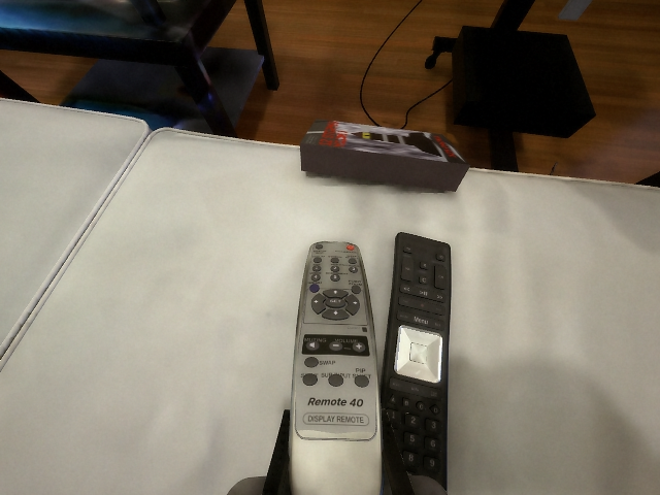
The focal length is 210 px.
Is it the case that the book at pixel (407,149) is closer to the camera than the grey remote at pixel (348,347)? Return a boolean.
False
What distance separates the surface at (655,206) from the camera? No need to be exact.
9 inches.
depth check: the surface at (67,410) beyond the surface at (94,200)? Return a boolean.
False
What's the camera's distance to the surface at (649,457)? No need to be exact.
6 inches.
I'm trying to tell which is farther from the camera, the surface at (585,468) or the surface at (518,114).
The surface at (518,114).
